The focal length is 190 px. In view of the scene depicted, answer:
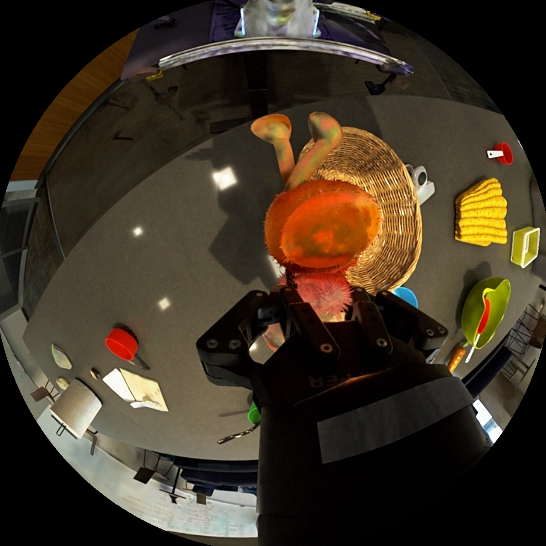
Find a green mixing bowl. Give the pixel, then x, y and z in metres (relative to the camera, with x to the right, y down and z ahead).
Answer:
[471, 308], at (0.440, 0.078, 0.257)

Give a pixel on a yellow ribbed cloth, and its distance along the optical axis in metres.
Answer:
[472, 206], 0.211 metres

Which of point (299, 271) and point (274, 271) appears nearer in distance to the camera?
point (299, 271)

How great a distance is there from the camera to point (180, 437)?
1.568ft

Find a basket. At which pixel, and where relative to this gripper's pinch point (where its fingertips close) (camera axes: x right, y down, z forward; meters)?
[377, 251], offset (0.128, -0.039, 0.099)

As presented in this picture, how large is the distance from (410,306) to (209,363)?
0.120 m

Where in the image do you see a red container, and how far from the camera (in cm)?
[116,339], 27.4 cm

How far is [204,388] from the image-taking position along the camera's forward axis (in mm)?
366

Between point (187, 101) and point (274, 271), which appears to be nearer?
point (274, 271)

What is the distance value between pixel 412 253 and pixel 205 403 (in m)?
0.533

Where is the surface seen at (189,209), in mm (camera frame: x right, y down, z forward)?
(-122, -93, 253)

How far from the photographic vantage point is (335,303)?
118 mm

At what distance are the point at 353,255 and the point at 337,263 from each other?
0.044 feet

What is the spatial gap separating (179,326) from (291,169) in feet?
1.020

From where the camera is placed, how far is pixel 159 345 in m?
0.329

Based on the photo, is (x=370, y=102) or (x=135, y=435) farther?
(x=135, y=435)

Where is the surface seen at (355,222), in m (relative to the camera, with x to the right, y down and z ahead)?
(0.050, -0.031, 0.106)

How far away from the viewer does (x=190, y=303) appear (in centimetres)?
29.9

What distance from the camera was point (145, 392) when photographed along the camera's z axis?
1.263 ft

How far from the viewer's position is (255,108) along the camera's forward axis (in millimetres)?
683

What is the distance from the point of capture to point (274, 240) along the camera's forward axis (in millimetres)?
132
